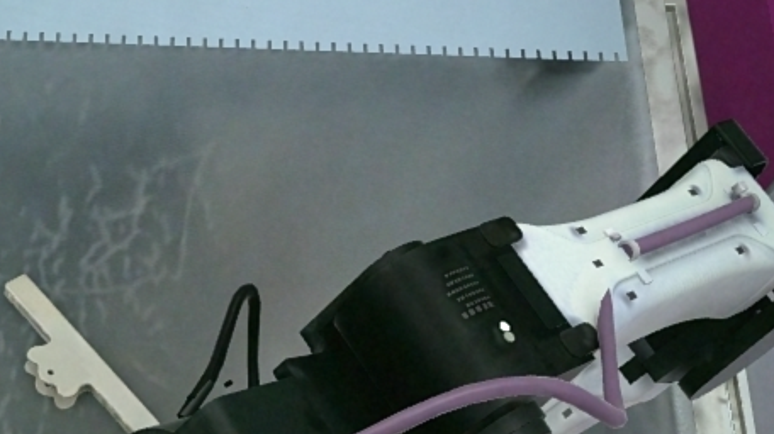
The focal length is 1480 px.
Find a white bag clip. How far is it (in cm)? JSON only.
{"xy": [46, 363], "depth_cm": 99.6}
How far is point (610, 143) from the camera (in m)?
1.134
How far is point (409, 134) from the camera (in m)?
1.122
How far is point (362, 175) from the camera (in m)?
1.103
